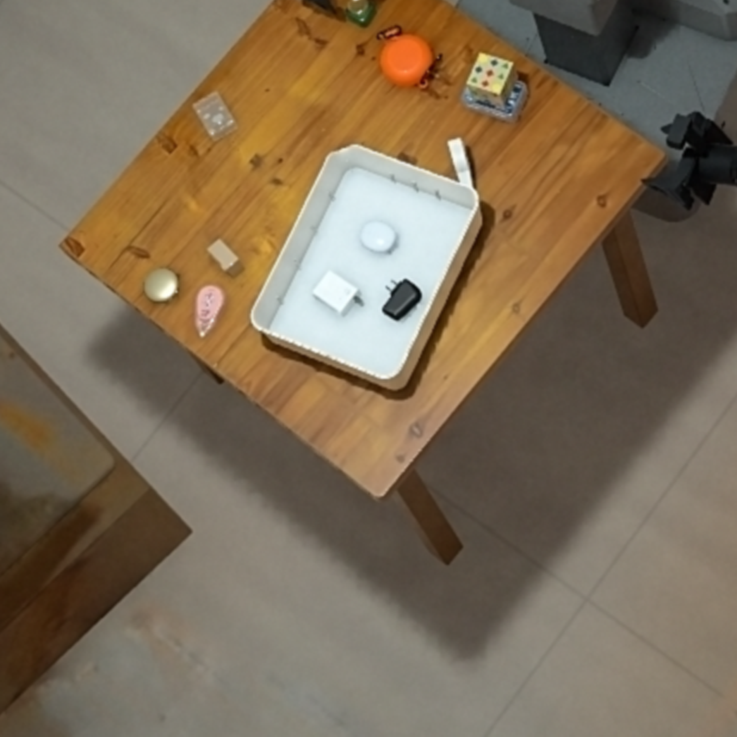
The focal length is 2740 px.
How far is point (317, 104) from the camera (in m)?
4.257
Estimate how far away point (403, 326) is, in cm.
408.6
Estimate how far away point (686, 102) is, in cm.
459.4
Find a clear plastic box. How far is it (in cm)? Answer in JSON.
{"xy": [212, 117], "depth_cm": 425.4}
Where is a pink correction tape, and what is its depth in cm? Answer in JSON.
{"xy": [210, 310], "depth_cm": 414.5}
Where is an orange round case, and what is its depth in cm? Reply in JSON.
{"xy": [402, 52], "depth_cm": 421.7}
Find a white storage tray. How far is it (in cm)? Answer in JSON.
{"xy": [438, 205], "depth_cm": 414.8}
